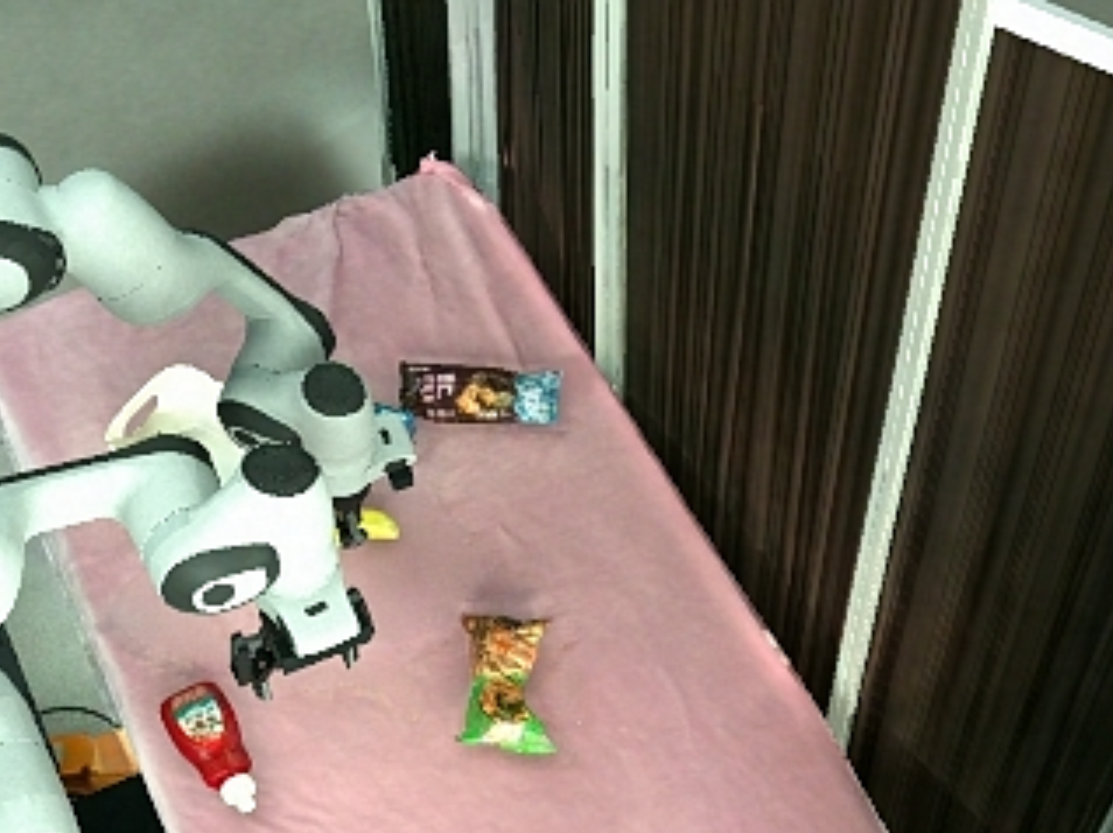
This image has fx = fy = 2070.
Determine whether the red ketchup bottle @ <204, 708> is wider than 0.1 ft. -> yes
